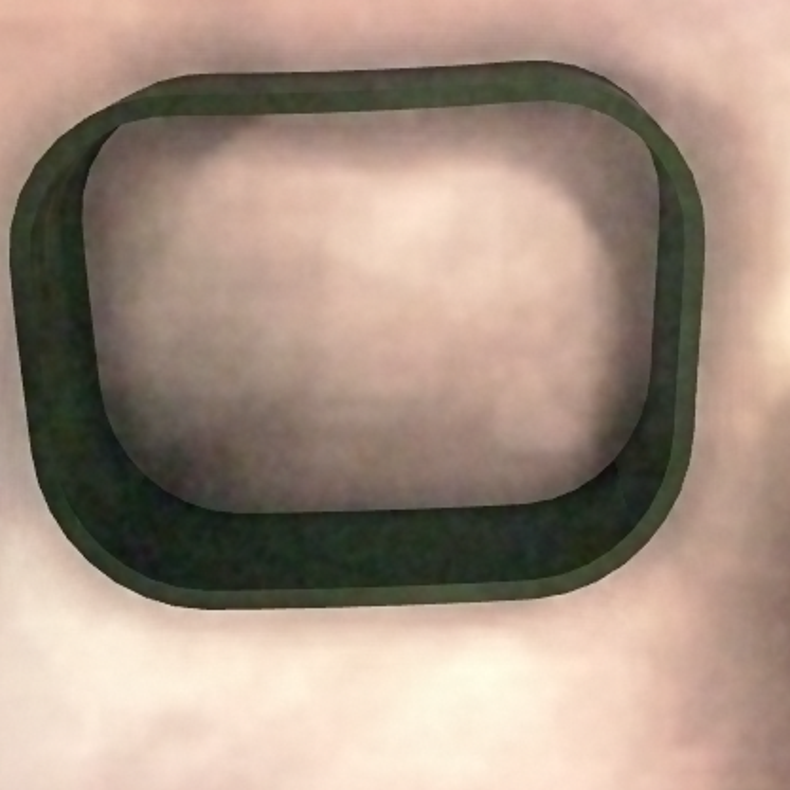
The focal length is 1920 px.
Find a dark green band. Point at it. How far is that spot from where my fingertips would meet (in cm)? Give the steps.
Where the fingertips would meet: pixel (459, 368), depth ≈ 12.6 cm
Dark green band: pixel (385, 542), depth ≈ 14.3 cm
Ahead = object depth − fingertip depth = 14.3 − 12.6 = 1.7 cm
Right of the fingertips ≈ -0.6 cm
Down from the fingertips ≈ 1.4 cm
Distance = √(ahead² + right² + down²) = √(1.7² + (-0.6)² + 1.4²) = 2.3 cm
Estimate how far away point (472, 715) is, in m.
0.15
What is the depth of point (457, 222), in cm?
14.8
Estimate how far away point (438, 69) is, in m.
0.14
